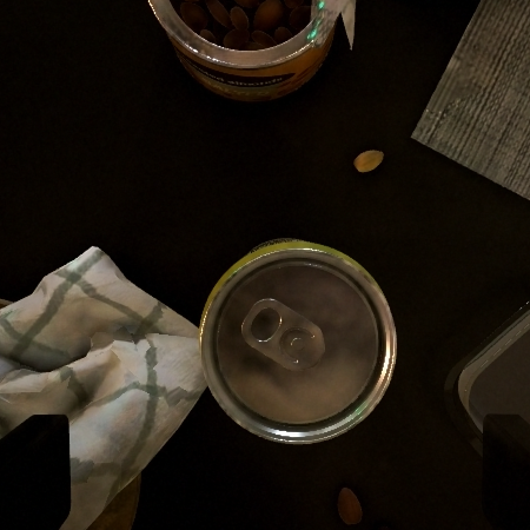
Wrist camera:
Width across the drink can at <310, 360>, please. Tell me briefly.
About 56 mm.

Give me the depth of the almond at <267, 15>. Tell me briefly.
About 262 mm from the camera.

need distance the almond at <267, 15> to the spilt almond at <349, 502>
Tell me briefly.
239 mm

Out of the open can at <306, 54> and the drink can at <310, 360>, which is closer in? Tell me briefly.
Closer: the drink can

